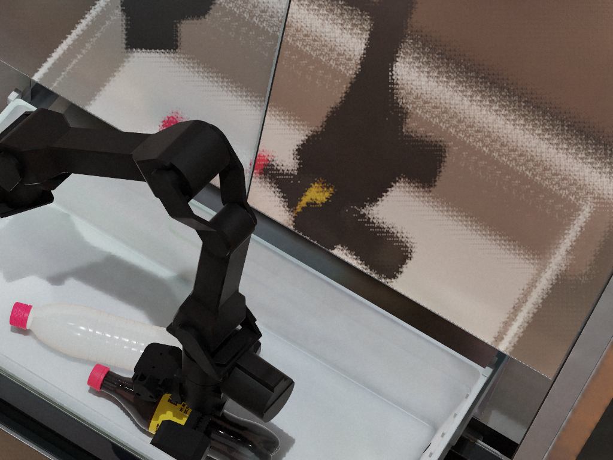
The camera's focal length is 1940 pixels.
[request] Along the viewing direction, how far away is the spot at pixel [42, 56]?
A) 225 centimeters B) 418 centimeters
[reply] A) 225 centimeters
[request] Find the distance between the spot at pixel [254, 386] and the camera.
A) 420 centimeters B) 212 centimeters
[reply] B) 212 centimeters
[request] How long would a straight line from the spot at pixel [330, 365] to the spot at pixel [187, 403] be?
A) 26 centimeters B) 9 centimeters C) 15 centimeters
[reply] A) 26 centimeters
